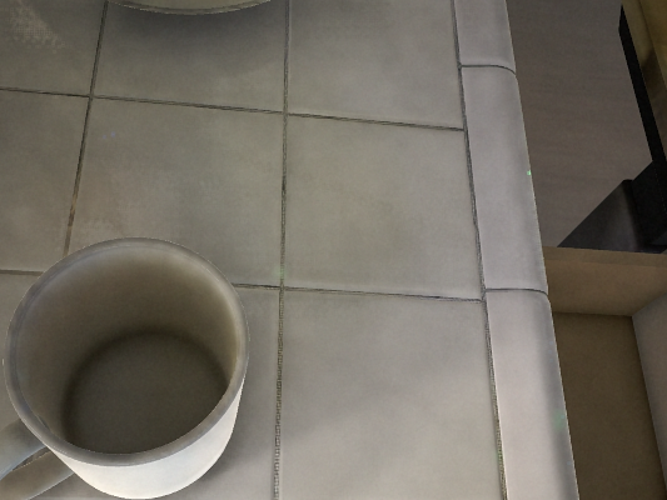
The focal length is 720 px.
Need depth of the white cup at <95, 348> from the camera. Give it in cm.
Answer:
33.8
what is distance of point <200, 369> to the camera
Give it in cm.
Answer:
34.7
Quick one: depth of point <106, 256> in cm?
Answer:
27.3
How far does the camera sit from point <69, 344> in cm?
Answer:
31.1
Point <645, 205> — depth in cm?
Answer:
78.3
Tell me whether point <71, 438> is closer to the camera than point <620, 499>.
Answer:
Yep
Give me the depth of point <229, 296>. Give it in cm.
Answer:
26.7
